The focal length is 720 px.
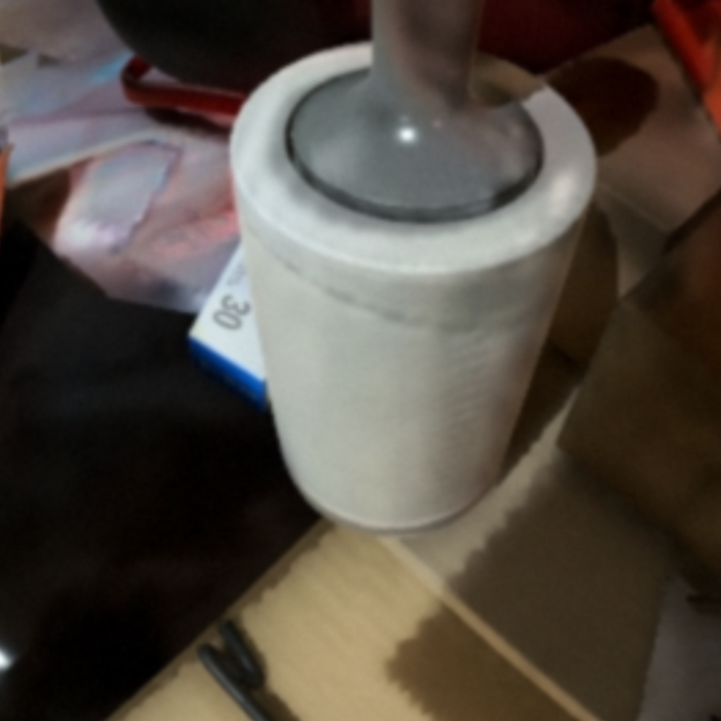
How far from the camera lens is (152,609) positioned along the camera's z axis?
0.182m

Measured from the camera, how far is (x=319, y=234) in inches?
4.21

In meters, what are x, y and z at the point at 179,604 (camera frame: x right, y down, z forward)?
(-0.050, 0.066, 0.185)

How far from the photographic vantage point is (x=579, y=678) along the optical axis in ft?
0.570

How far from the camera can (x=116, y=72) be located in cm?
31.1

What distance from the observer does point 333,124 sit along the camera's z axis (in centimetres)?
11.7

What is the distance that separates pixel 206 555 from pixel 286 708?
0.157 ft

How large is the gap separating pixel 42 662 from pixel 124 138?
0.191 meters

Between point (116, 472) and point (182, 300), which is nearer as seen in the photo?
point (116, 472)

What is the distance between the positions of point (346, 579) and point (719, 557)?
0.351 feet

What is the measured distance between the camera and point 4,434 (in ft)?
0.648

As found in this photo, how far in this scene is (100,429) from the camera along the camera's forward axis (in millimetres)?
198

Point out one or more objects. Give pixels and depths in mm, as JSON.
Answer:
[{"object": "white lint roller", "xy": [409, 308], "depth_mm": 110}]

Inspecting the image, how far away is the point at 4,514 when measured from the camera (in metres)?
0.184

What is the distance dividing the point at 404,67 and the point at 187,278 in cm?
15.0

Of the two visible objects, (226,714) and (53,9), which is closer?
(226,714)

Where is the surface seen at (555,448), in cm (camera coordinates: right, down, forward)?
(5.9, 2.8, 21.4)

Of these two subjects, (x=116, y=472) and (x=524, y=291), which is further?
(x=116, y=472)
